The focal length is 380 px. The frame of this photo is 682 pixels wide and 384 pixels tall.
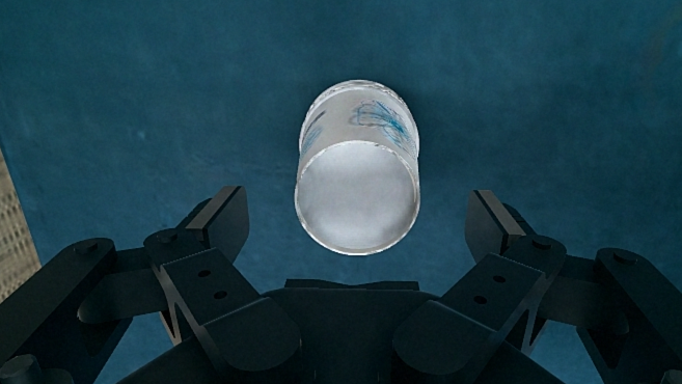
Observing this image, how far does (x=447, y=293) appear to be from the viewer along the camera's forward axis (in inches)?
2.92

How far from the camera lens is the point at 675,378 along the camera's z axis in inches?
2.39

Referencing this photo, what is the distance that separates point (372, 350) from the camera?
0.07 m

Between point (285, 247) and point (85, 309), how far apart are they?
18.8 centimetres

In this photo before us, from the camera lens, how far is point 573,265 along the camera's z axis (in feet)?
0.33

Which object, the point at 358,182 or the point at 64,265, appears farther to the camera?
the point at 358,182

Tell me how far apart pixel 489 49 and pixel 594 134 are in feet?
0.30

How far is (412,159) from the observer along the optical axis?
0.539 feet

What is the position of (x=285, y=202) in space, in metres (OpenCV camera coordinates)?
(-0.039, 0.008, 0.273)

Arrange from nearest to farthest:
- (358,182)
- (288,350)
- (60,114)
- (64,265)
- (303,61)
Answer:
(288,350)
(64,265)
(358,182)
(303,61)
(60,114)

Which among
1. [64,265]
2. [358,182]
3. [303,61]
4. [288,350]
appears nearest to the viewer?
[288,350]

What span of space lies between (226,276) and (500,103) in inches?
8.44

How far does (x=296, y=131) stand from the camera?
252 millimetres

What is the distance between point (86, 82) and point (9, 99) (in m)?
0.05

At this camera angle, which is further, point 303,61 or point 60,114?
point 60,114

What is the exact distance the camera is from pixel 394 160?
15.5 centimetres

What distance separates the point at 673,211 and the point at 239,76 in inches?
12.22

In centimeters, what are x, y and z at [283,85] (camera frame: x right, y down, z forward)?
(-3.6, -6.7, 24.1)

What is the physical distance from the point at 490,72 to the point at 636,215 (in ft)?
0.50

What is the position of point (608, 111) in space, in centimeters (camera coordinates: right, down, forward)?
(17.1, -5.1, 23.6)

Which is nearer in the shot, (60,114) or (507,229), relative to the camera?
(507,229)

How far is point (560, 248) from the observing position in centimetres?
9.8

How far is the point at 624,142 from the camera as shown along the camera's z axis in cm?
24.3
